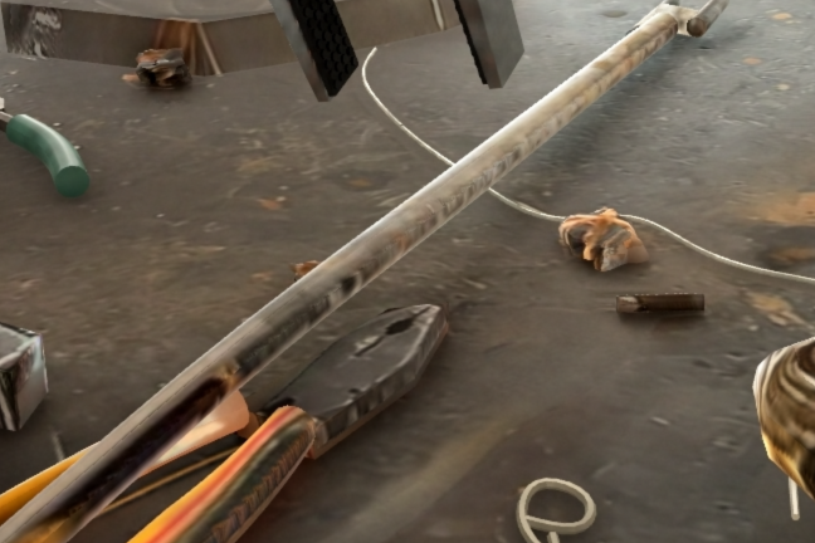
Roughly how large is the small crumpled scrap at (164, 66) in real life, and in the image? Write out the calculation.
Physical size ≈ 2.4 cm
Endpoints: (135, 68), (187, 66)
Apparent size = sqrt((187 - 135)^2 + (68 - 66)^2) = 52 px
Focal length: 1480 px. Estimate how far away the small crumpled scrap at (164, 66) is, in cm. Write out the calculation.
Depth = focal length * physical size / apparent size = 1480 * 2.4 / 52 = 68.3 cm
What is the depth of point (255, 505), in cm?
36.2
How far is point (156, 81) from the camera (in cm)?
67.6
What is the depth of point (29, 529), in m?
0.329
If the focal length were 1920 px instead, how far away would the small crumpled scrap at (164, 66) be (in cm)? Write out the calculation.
Depth = focal length * physical size / apparent size = 1920 * 2.4 / 52 = 88.6 cm
